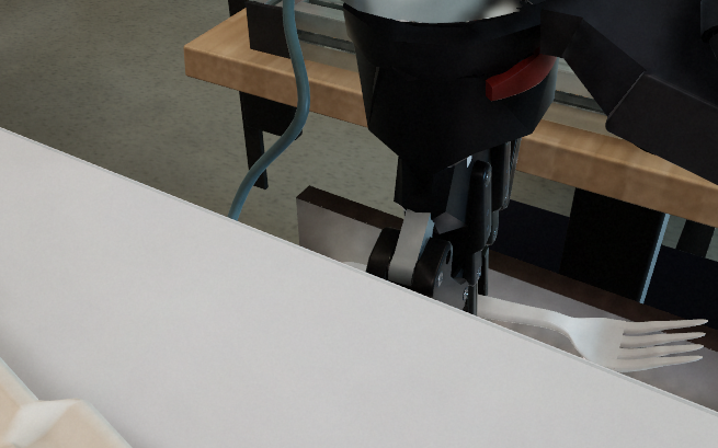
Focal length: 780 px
The 3D distance between the white utensil at (594, 341) and the spot at pixel (437, 412) comes to 21.9 centimeters.
The 3D distance between the spot at pixel (459, 249) and the spot at pixel (637, 245) comes to 43.8 centimeters.
The 3D distance between the spot at pixel (273, 184) and the spot at pixel (464, 93) comes to 148.1 centimeters.
The 3D distance between the spot at pixel (436, 210) and the spot at pixel (474, 76) comes to 5.6 centimeters.
